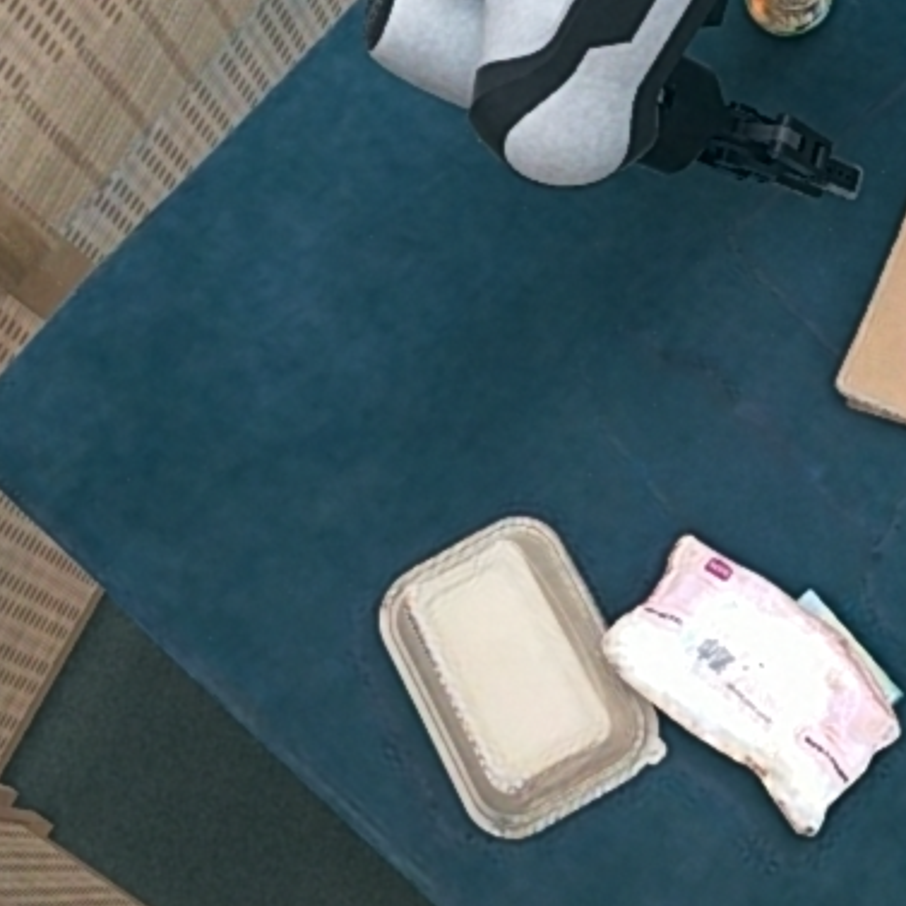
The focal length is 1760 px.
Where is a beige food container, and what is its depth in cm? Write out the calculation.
Position in the image: (481, 623)
Edge pixels: (445, 550), (585, 804)
Apparent size = √((585 − 445)² + (804 − 550)²) = 290 px
True size ≈ 18.6 cm
Distance from the camera = focal length × true size / apparent size = 1760 × 18.6 / 290 = 112.9 cm
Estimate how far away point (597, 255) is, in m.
1.250
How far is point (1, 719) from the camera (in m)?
1.809
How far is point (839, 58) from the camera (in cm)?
128.2
